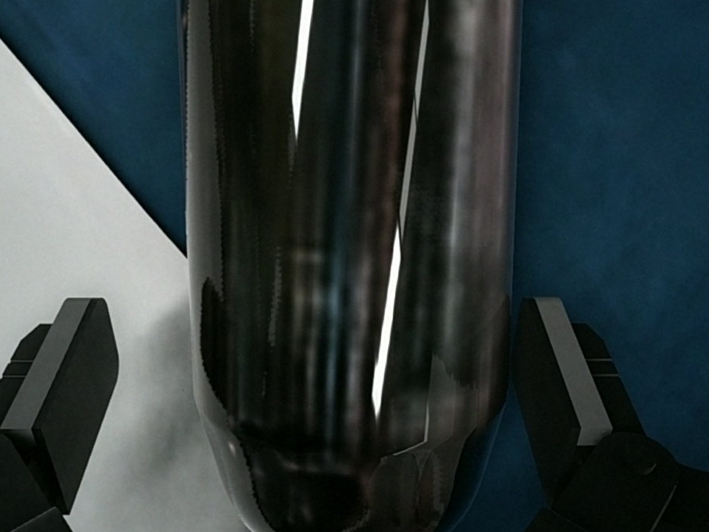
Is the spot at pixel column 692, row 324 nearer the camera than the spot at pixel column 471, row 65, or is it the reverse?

spot at pixel column 471, row 65

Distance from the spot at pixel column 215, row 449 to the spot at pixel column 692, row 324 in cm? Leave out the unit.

12.5

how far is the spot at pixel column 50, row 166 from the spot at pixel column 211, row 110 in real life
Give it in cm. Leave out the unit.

7.1

